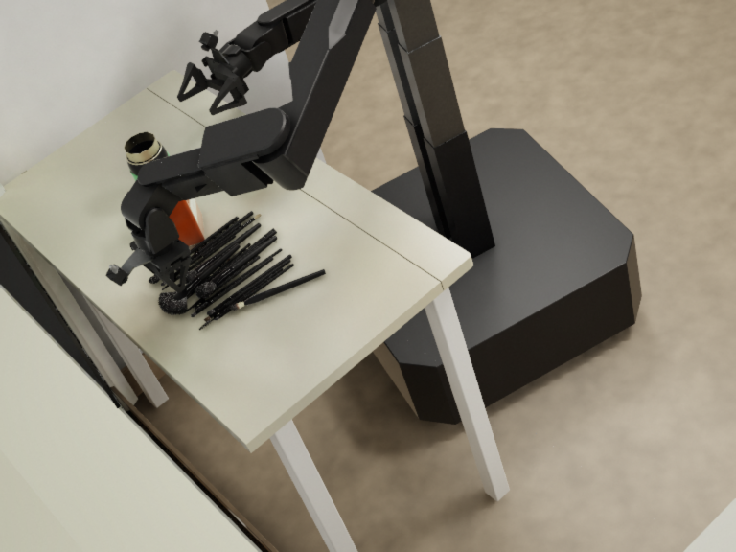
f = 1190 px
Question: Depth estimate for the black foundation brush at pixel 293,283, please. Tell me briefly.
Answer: Close to 2.11m.

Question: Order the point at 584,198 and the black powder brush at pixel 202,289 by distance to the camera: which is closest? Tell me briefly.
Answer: The black powder brush at pixel 202,289, by the look of it.

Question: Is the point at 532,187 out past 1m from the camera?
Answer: yes

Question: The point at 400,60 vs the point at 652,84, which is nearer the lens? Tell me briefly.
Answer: The point at 400,60, it seems.

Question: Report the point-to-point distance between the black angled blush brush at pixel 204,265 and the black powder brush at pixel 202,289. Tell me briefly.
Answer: Looks like 0.07m.

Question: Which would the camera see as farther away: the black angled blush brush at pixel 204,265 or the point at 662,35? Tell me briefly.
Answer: The point at 662,35 is more distant.

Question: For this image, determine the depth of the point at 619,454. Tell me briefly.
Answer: Depth: 2.58m.

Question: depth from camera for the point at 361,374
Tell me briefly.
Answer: The point at 361,374 sits about 2.92m away.

